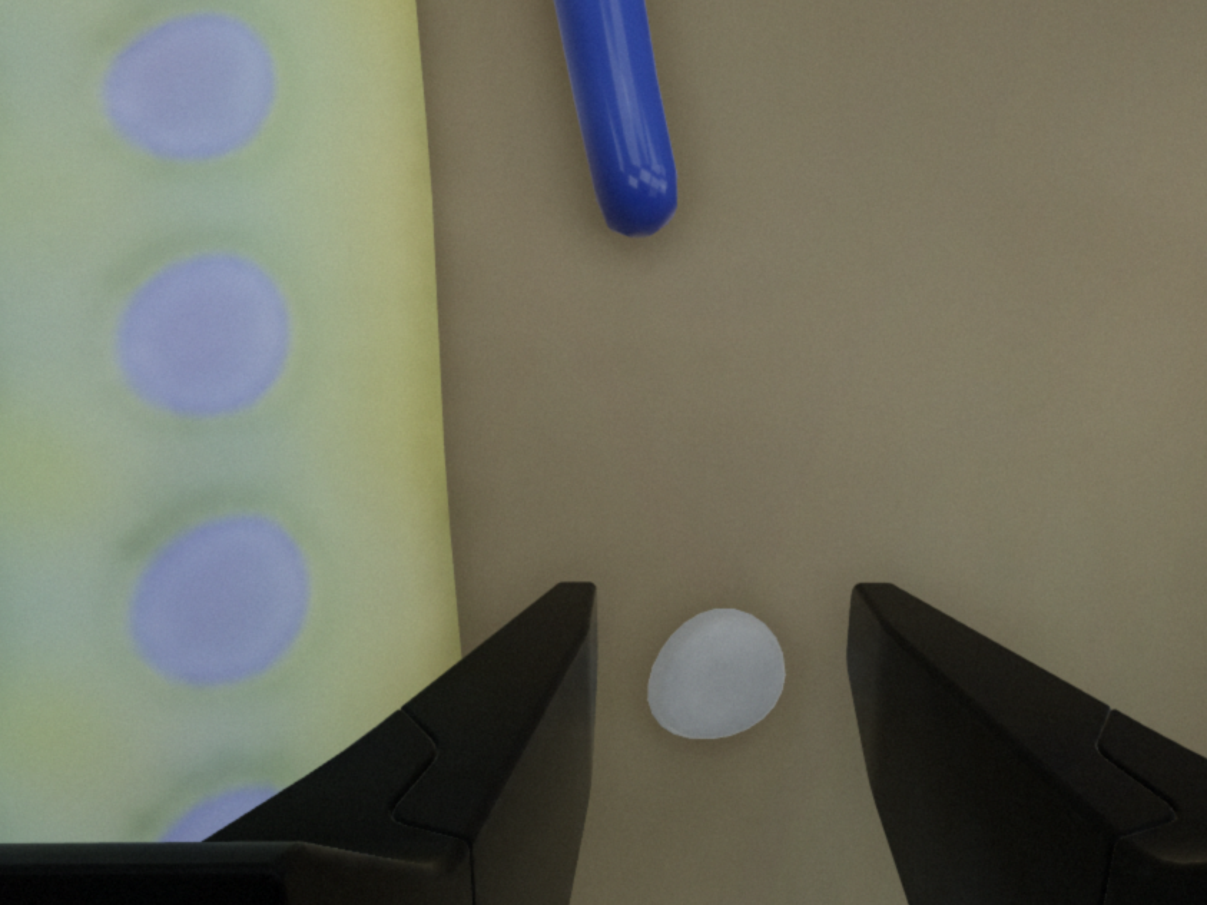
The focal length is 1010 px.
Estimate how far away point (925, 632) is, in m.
0.092
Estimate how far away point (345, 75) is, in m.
0.121
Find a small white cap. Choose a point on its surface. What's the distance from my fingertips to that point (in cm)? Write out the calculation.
Where the fingertips would meet: pixel (723, 629), depth ≈ 11.1 cm
Small white cap: pixel (723, 692), depth ≈ 11.4 cm
Ahead = object depth - fingertip depth = 11.4 - 11.1 = 0.3 cm
Right of the fingertips ≈ 0.0 cm
Down from the fingertips ≈ 0.8 cm
Straight-line distance = sqrt(ahead^2 + right^2 + down^2) = sqrt(0.3^2 + 0.0^2 + 0.8^2) = 0.9 cm
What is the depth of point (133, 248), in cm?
11.5
